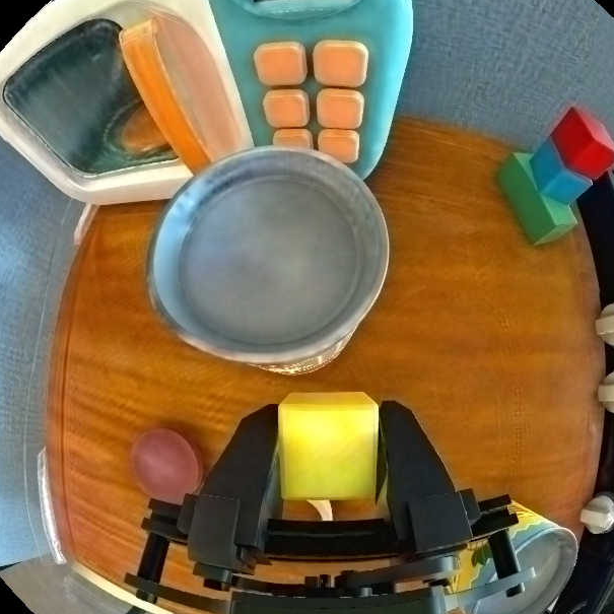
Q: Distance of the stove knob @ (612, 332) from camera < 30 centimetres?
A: Yes.
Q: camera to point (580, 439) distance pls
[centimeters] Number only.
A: 11.6
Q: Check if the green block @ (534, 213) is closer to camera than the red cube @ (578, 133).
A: No.
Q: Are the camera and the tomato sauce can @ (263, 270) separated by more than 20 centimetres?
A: No.
